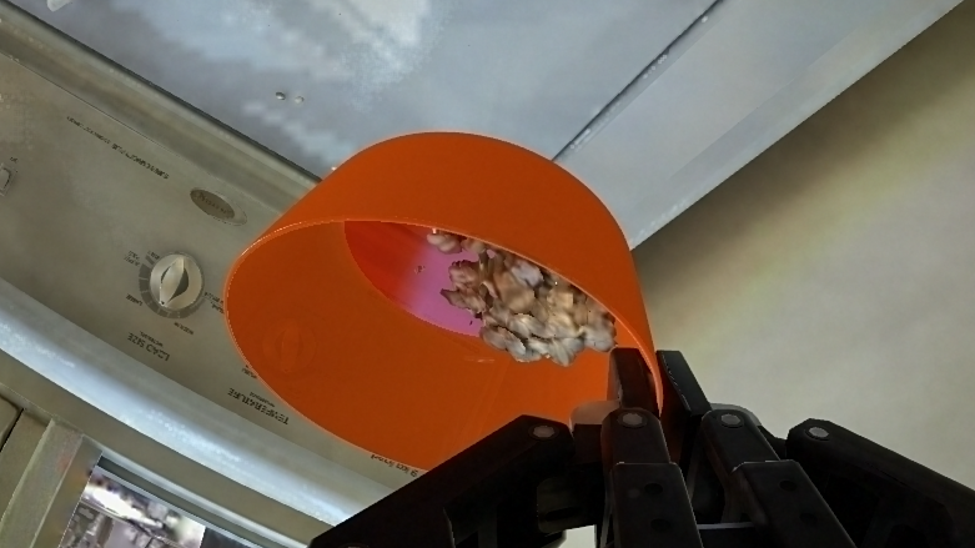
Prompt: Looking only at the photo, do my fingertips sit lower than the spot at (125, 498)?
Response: No.

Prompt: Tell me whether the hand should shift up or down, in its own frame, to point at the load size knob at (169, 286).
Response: Down.

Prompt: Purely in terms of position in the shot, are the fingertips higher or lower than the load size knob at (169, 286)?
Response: Lower.

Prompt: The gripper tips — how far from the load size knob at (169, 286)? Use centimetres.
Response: Around 34.3 cm.

